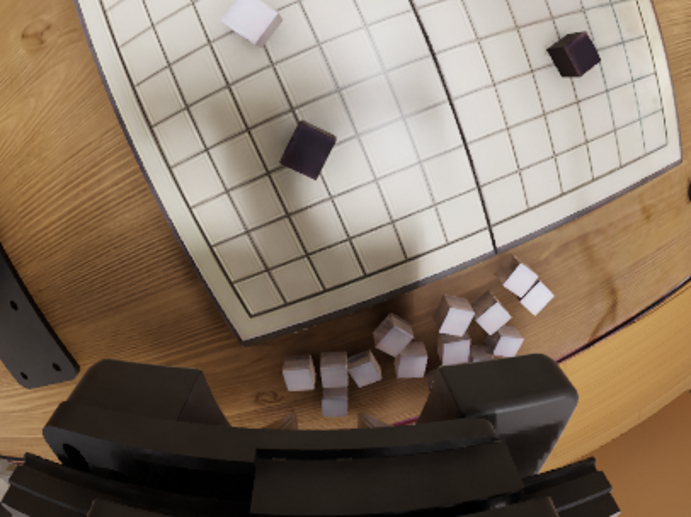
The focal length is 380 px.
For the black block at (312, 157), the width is 1 cm.
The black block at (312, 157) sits 10 cm from the camera.
